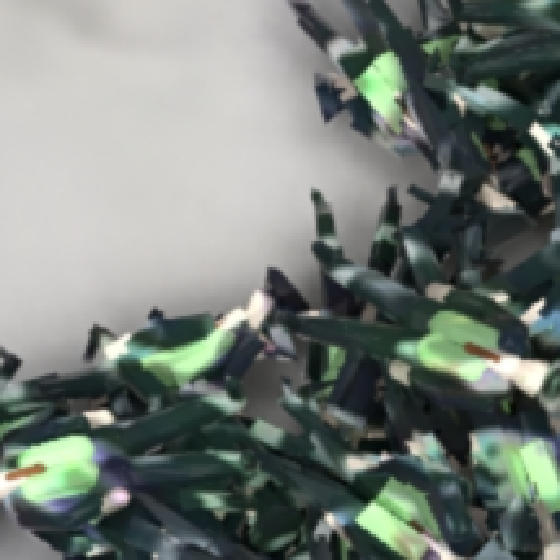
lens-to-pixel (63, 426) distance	16.4 in.
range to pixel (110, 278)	17.3 in.
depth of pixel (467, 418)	16.3 in.
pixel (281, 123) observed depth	17.5 in.
